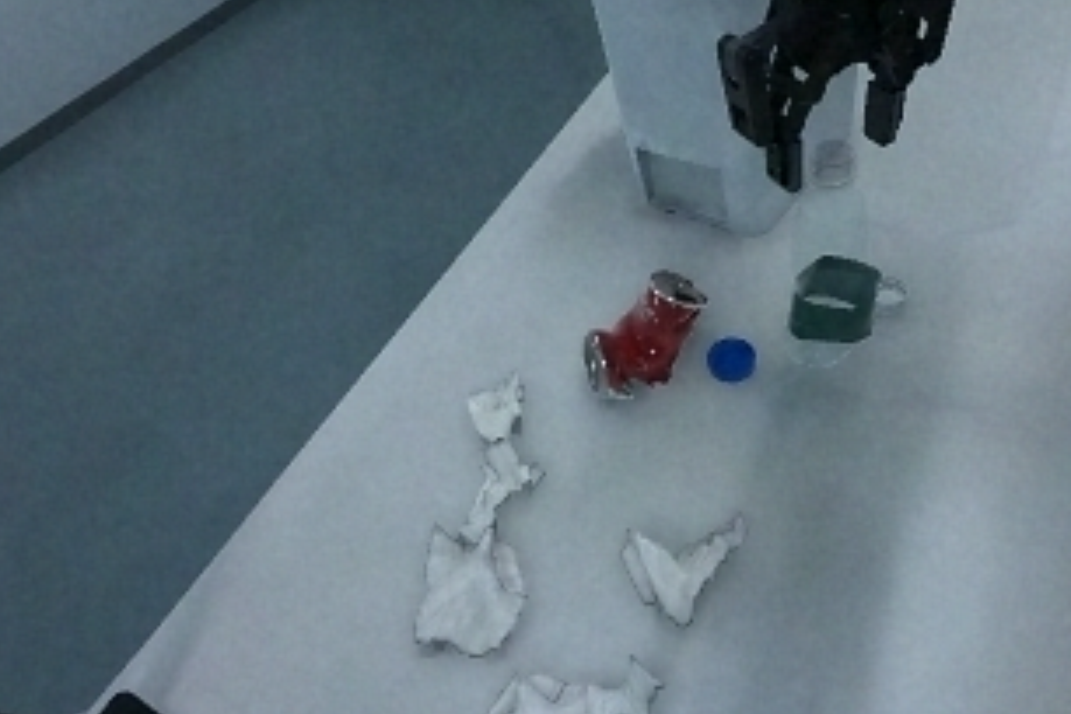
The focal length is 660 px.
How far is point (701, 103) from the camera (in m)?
0.558
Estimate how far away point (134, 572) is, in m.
1.498
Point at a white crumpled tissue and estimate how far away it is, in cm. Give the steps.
Pixel: (467, 617)
Edge pixels: (427, 581), (524, 599)
Span in pixels = sqrt((524 - 427)**2 + (599 - 581)**2) = 99 px
Real span ~ 7.2 cm
Depth = focal length * real span / span in pixels = 660 * 7.2 / 99 = 48.0 cm
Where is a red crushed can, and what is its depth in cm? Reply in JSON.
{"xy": [642, 344], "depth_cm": 55.8}
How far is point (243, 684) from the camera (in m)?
0.472
